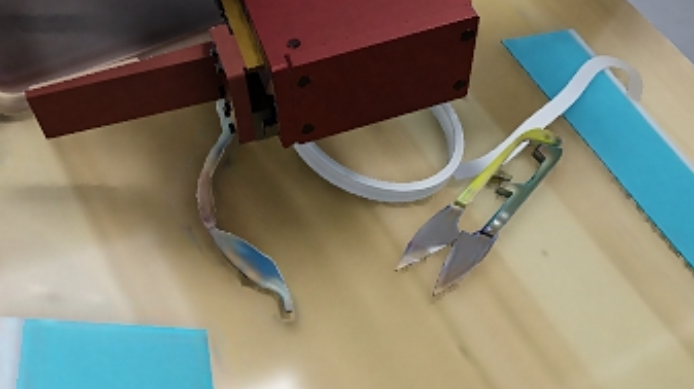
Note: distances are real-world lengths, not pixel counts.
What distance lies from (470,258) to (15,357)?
0.19 metres

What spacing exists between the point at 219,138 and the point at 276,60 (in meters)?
0.09

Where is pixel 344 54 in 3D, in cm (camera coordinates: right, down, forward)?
(-0.1, -4.6, 27.1)

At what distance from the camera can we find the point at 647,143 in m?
0.45

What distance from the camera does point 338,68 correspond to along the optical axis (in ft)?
0.90

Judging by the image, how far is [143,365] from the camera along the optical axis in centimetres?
27.7

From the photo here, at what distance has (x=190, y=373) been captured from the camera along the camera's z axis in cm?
28.2

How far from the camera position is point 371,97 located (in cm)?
29.4

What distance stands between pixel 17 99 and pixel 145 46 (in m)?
0.06

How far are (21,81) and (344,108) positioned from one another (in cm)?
13.5

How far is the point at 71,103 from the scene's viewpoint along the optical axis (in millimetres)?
282

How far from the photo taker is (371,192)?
358 mm

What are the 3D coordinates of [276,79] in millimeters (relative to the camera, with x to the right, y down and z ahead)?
(-23, -38, 269)

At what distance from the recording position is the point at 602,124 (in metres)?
0.45
